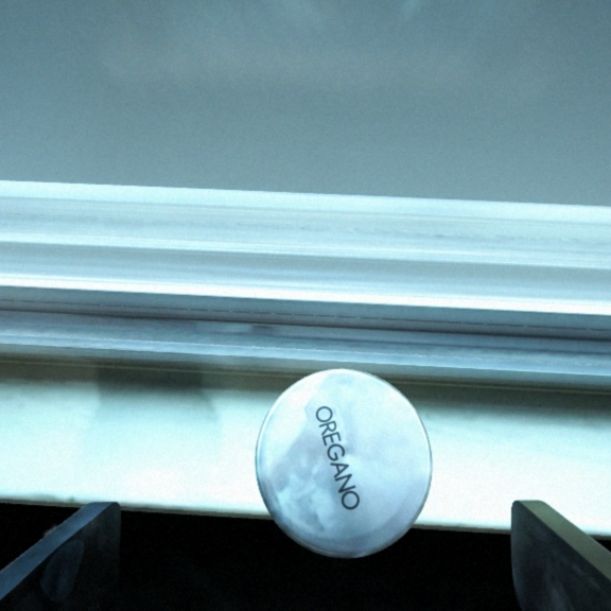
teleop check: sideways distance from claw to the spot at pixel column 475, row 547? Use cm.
It comes to 12.9 cm right.
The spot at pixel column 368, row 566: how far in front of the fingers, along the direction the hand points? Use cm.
Around 23.7 cm to go.
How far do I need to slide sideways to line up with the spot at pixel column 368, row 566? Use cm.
Should be 4.2 cm right.
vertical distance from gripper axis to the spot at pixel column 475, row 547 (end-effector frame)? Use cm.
Estimate: 13.3 cm down.
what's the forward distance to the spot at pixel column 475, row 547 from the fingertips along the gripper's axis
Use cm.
24.0 cm along the approach axis.
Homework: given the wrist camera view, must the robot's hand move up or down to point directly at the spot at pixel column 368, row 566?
Head down to aim at the spot at pixel column 368, row 566.
